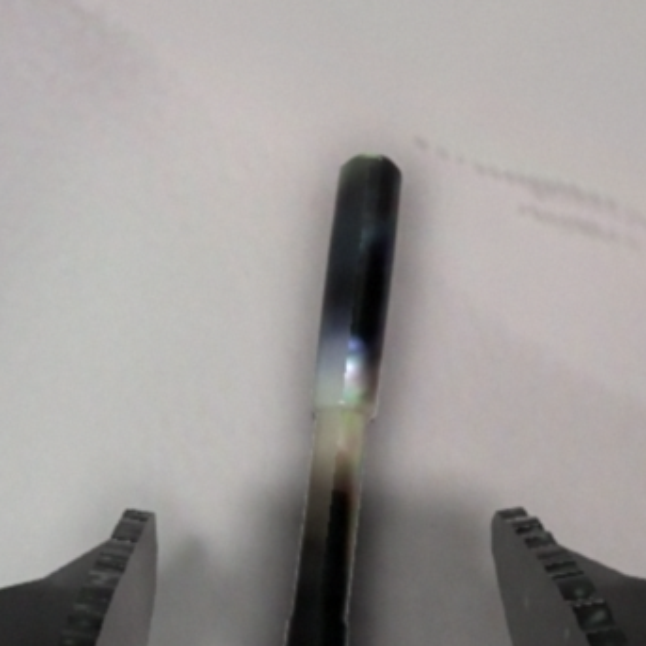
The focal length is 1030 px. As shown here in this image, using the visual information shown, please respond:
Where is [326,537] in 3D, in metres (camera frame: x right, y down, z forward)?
(0.001, 0.038, 0.182)

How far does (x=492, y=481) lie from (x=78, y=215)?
0.348ft

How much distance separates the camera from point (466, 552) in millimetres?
190

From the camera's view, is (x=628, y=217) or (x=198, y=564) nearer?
(x=198, y=564)

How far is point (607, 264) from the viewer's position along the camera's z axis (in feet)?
0.694

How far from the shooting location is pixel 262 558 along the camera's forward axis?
19.2cm

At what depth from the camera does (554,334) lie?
206 mm

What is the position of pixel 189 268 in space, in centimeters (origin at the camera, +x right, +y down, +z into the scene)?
(-2.8, -1.2, 21.9)

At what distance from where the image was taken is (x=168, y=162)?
0.230 metres

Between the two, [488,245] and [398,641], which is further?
[488,245]

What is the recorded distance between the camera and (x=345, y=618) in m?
0.180

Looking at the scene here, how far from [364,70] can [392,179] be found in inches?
1.46

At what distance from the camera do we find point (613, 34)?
233 mm

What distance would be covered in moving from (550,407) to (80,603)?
12.7 cm

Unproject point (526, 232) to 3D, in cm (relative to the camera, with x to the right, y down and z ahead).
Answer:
(4.1, -1.8, 21.6)

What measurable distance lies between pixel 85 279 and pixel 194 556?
0.216 ft

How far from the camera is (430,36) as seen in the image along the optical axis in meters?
0.237

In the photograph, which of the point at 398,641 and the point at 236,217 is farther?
the point at 236,217

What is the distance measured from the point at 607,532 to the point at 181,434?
83 mm

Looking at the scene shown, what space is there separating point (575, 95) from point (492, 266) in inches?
1.72

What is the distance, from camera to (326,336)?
19.7 cm
